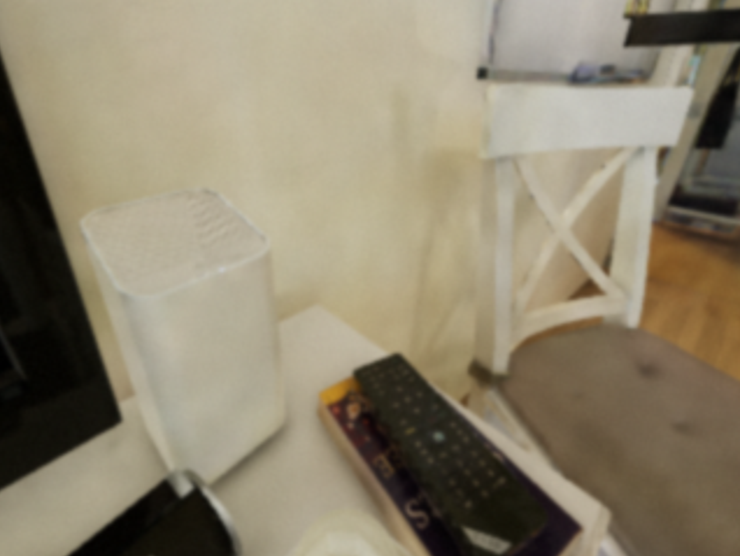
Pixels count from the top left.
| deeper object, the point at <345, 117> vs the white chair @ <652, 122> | The white chair @ <652, 122> |
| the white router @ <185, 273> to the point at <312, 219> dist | 286 millimeters |
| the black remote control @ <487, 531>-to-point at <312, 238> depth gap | 261 millimeters |
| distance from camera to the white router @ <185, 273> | 216 millimeters |
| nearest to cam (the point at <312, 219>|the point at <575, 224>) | The point at <312, 219> |
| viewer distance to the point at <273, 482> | 307 millimeters |
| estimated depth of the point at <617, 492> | 491 millimeters |
